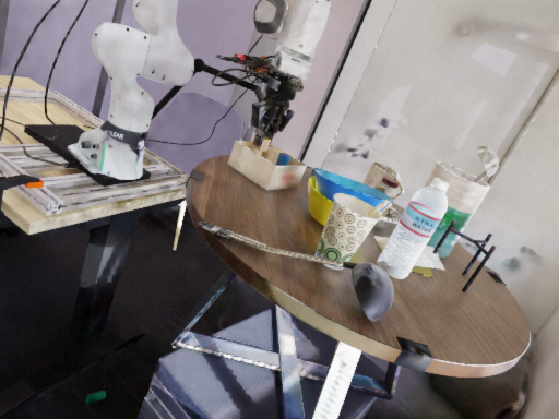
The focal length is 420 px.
please estimate depth for the wooden box at (244, 152)
Give it in meters. Answer: approx. 0.96 m
I'm trying to tell which is farther from the camera, the plastic water bottle at (408, 227) or the point at (552, 292). Answer: the point at (552, 292)
Is the camera closer to the ladle at (372, 289) than to the black stand at (461, 235)? Answer: yes
Ranking the point at (182, 256) and the point at (547, 165) by distance from the camera, which comes out farther? Answer: the point at (182, 256)
